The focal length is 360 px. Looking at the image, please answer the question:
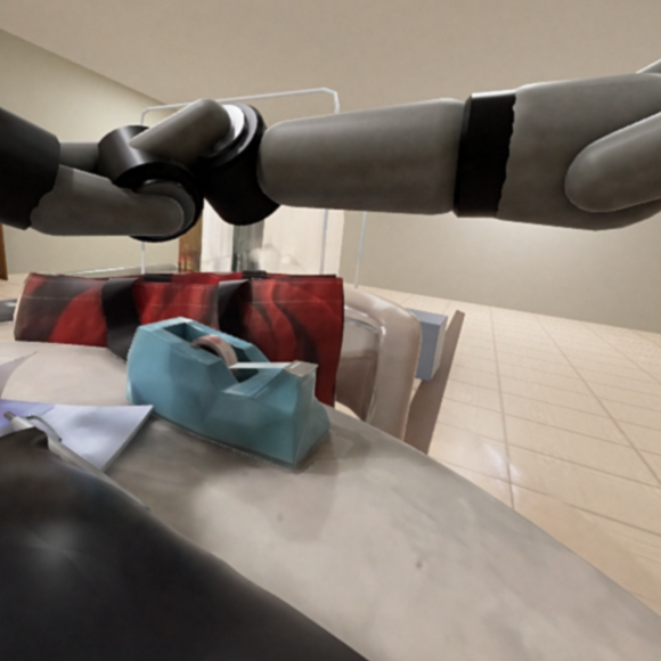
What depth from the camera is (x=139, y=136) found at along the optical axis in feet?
0.660

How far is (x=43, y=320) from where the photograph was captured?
1.316 ft

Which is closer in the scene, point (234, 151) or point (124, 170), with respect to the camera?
point (124, 170)

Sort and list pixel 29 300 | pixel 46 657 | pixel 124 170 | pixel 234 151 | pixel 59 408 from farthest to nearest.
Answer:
pixel 29 300
pixel 59 408
pixel 234 151
pixel 124 170
pixel 46 657

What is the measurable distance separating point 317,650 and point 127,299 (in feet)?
1.314

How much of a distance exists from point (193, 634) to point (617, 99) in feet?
0.800

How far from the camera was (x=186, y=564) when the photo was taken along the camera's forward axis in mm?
120

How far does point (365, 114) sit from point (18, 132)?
176mm

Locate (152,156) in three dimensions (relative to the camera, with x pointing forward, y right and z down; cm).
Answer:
(19.7, -10.4, -10.1)

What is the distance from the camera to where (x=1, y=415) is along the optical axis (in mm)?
240

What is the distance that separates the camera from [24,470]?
143 millimetres

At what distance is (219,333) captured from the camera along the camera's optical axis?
11.72 inches

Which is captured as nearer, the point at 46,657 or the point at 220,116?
the point at 46,657

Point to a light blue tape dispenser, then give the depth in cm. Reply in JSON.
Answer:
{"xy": [184, 393], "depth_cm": 25.8}

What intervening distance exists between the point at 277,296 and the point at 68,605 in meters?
0.341

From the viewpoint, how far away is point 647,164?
0.462 ft

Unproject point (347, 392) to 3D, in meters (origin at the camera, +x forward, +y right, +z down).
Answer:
(0.544, 0.021, 0.091)

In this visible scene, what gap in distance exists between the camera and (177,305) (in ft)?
1.407
